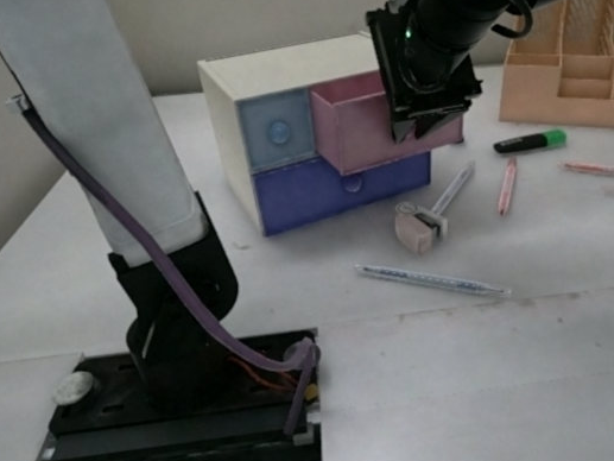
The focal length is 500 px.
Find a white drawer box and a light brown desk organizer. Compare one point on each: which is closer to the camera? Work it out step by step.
White drawer box: at (342, 156), depth ≈ 49.7 cm
Light brown desk organizer: at (549, 77), depth ≈ 74.9 cm
Depths: 49.7 < 74.9
Closer to the camera: white drawer box
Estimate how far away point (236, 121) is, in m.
0.497
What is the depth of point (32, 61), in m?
0.232
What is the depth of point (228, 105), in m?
0.509
